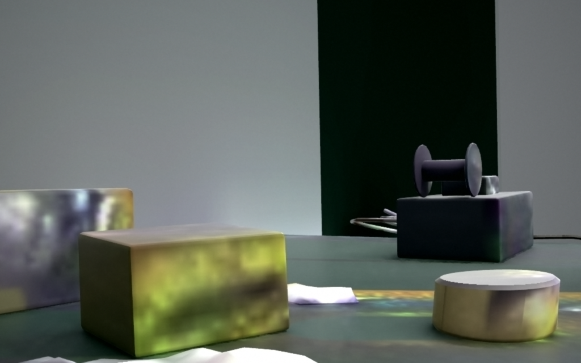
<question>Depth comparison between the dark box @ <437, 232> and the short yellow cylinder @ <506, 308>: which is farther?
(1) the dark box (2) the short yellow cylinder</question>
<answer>1</answer>
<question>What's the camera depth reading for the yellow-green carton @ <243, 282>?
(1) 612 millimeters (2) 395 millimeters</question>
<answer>2</answer>
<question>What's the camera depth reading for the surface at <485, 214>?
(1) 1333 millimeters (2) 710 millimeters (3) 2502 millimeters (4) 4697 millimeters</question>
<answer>2</answer>
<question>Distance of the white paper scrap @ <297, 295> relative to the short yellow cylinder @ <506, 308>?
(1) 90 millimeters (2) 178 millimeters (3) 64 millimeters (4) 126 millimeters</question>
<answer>2</answer>
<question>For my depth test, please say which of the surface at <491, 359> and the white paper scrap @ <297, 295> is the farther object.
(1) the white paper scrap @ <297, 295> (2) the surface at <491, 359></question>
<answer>1</answer>
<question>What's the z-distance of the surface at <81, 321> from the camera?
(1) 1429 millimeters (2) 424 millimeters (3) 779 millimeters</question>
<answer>2</answer>
